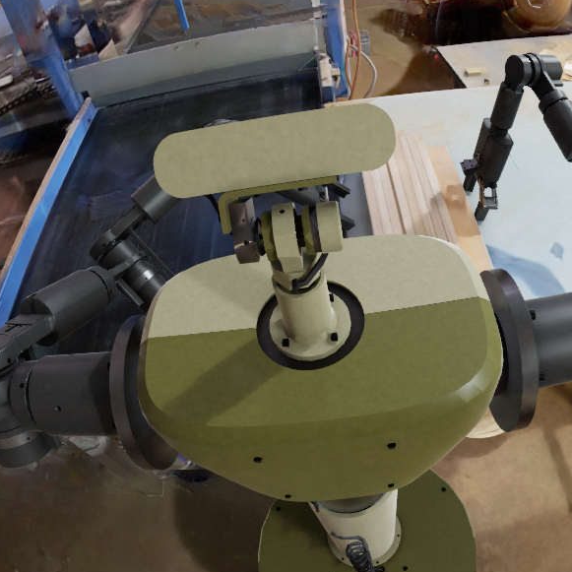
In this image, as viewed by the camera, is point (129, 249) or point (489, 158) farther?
point (489, 158)

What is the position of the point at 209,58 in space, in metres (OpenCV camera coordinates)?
(-0.256, -0.730, 1.510)

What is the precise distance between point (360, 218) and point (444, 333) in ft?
2.399

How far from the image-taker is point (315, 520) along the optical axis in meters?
1.257

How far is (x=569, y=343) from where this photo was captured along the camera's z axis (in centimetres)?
42.4

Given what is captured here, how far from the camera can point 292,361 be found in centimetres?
40.8

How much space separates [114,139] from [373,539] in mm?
1347

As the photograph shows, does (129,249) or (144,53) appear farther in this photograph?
(144,53)

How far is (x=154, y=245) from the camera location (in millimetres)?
1169

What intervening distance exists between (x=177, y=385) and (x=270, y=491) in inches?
7.15

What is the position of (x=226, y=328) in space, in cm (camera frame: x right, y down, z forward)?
(-5.1, 3.6, 43.1)

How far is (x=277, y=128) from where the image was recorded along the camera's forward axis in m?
0.300

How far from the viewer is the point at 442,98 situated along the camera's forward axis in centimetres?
132.4

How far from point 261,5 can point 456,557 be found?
2.256m

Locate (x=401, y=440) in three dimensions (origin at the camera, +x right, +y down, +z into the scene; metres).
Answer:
(0.090, 0.124, 0.384)

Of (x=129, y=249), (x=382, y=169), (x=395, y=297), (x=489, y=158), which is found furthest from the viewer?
(x=382, y=169)

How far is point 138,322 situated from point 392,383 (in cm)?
26.0

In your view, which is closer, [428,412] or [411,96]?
[428,412]

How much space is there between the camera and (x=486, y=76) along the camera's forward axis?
1.805 metres

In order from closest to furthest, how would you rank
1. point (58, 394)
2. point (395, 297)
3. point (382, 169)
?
point (395, 297) → point (58, 394) → point (382, 169)

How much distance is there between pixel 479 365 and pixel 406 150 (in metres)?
0.834

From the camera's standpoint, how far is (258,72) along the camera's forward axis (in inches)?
61.24

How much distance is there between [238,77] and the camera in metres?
1.568
